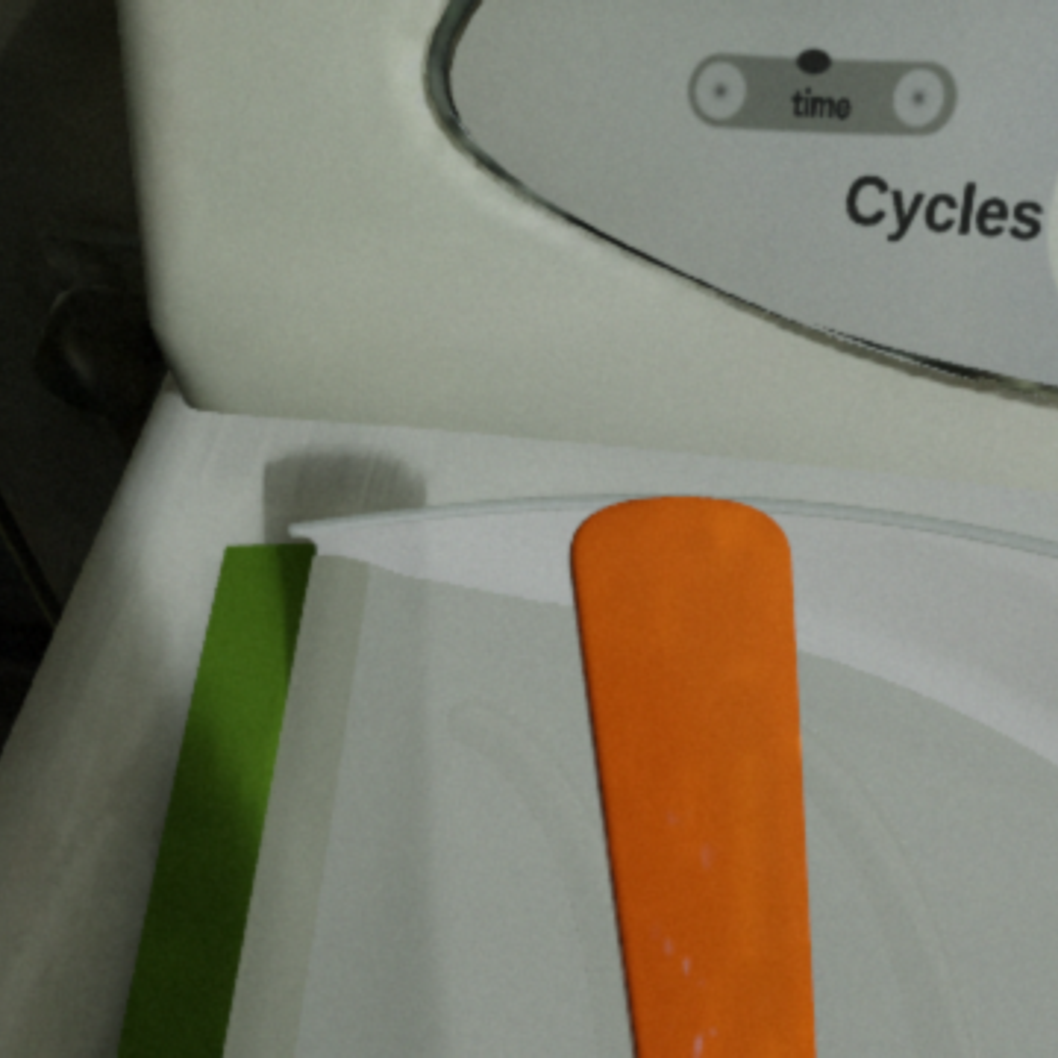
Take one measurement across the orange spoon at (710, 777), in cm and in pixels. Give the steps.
Real size ≈ 2.0 cm
Endpoints: (596, 784), (801, 773)
Size in pixels = √((801 − 596)² + (784 − 773)²) = 205 px
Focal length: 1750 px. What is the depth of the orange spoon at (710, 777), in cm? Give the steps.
Depth = focal length × real size ÷ size in pixels = 1750 × 2.0 ÷ 205 = 17.1 cm
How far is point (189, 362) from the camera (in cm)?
29.8
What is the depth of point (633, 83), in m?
0.256
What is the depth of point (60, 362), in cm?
77.4
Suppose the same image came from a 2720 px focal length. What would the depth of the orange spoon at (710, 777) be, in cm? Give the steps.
Depth = focal length × real size ÷ size in pixels = 2720 × 2.0 ÷ 205 = 26.5 cm
